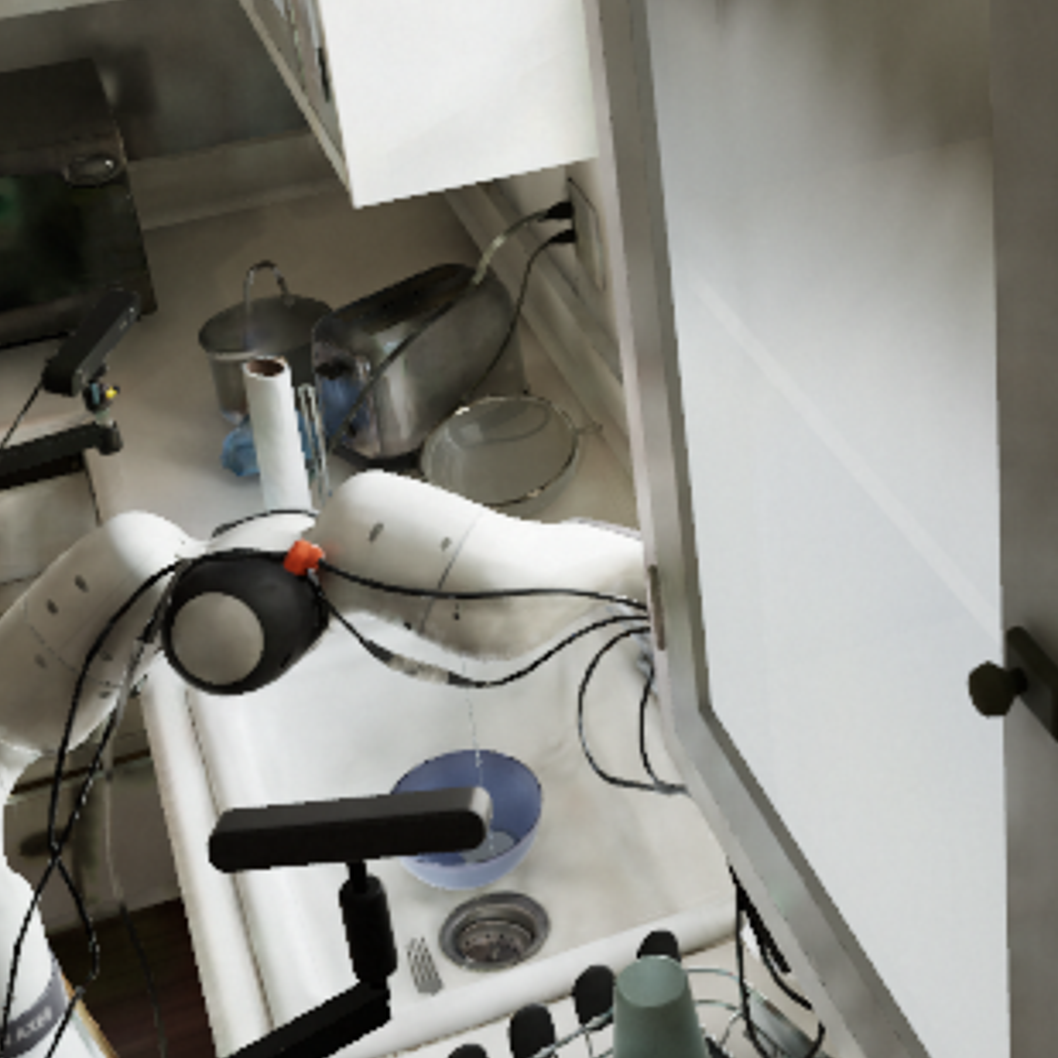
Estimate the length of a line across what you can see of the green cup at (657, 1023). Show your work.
True span ≈ 6.8 cm
Edge pixels: (613, 1023), (701, 1023)
Apparent span = 701 − 613 = 88 px
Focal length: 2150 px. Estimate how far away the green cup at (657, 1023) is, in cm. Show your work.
Distance = focal length × true span / apparent span = 2150 × 6.8 / 88 = 166.1 cm
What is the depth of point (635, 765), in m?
2.306
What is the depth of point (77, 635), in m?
1.608
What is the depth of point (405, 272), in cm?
321.3
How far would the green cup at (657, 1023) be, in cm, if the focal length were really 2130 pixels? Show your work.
Distance = focal length × true span / apparent span = 2130 × 6.8 / 88 = 164.6 cm
